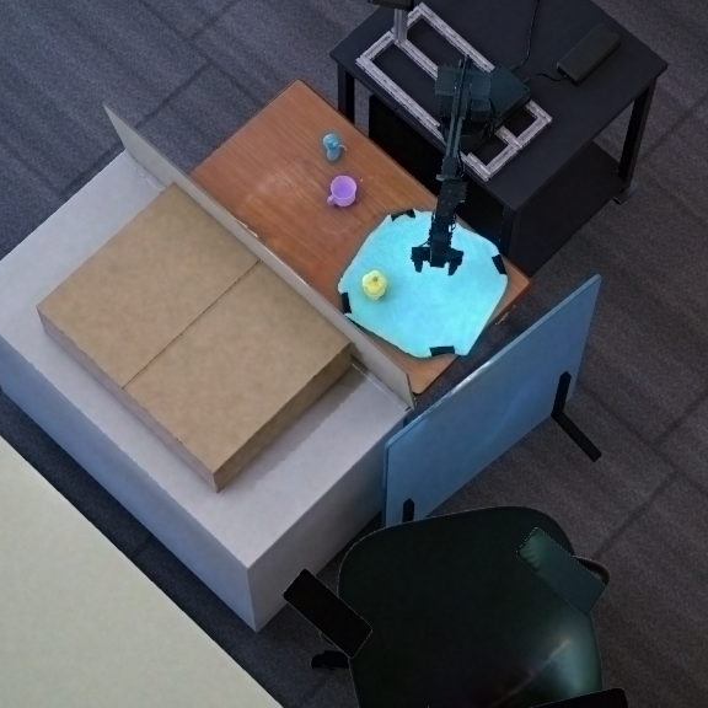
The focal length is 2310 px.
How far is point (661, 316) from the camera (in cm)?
535.3
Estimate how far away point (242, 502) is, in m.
4.559
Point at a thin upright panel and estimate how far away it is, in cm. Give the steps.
Location: (368, 350)
Opposite edges: (112, 122), (412, 392)
Size in the image = sqrt((412 - 112)^2 + (392 - 122)^2) = 404 px
Real size ≈ 83.4 cm
Distance = focal length * real size / size in the image = 2310 * 83.4 / 404 = 476.9 cm
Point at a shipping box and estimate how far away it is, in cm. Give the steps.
Location: (241, 330)
Opposite edges: (102, 246), (291, 424)
Size in the image = sqrt((291 - 102)^2 + (424 - 246)^2) = 260 px
Real size ≈ 51.8 cm
Distance = focal length * real size / size in the image = 2310 * 51.8 / 260 = 460.2 cm
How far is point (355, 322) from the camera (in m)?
4.583
